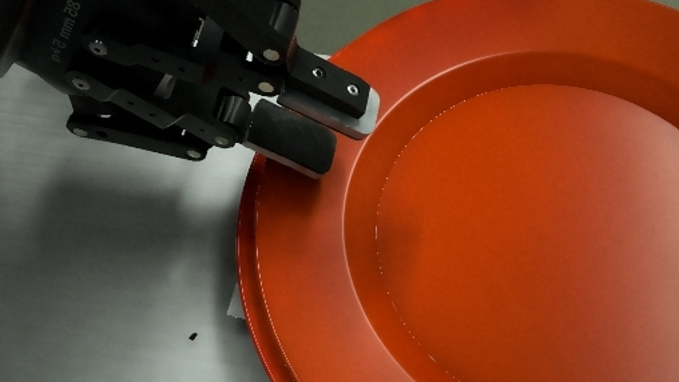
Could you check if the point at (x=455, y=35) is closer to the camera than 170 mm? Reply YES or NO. NO
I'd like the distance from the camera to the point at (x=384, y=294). roughly 329 mm
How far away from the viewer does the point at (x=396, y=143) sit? roughly 366 mm
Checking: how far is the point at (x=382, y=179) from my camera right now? roughly 358 mm
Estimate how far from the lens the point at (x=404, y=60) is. roughly 377 mm
